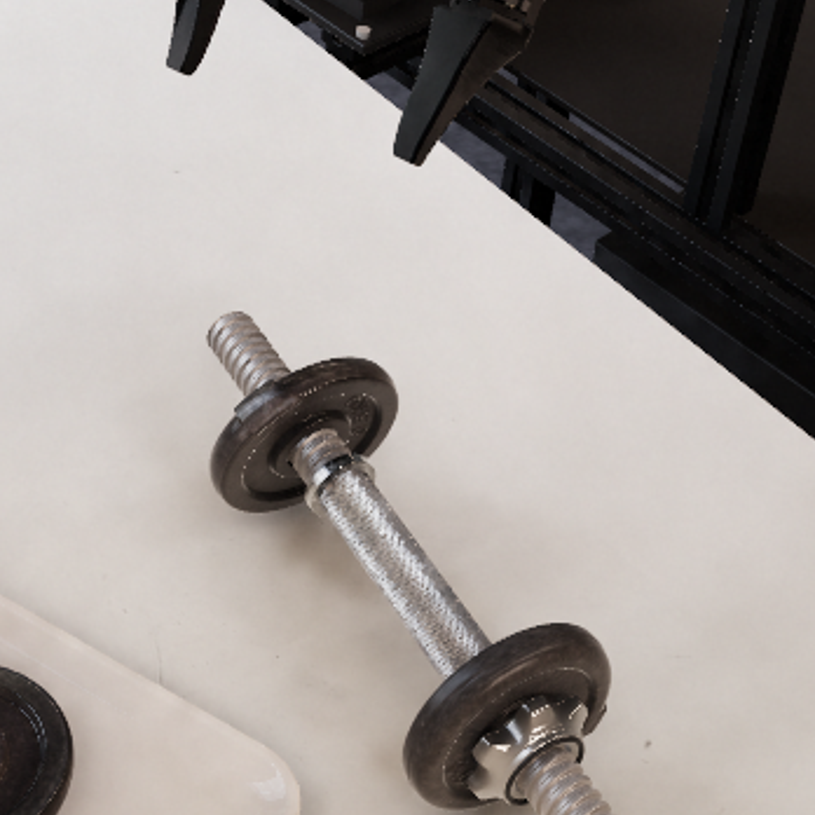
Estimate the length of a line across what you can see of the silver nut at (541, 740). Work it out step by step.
True size ≈ 5.5 cm
Endpoints: (475, 795), (585, 705)
Size in pixels = √((585 - 475)² + (795 - 705)²) = 142 px
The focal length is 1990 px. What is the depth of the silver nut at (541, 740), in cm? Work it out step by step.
Depth = focal length × true size / size in pixels = 1990 × 5.5 / 142 = 77.1 cm
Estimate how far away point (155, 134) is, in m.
1.154
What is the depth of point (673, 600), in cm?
91.7
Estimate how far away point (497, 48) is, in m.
0.827
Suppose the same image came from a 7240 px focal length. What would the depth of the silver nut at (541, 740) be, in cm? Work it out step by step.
Depth = focal length × true size / size in pixels = 7240 × 5.5 / 142 = 280.4 cm
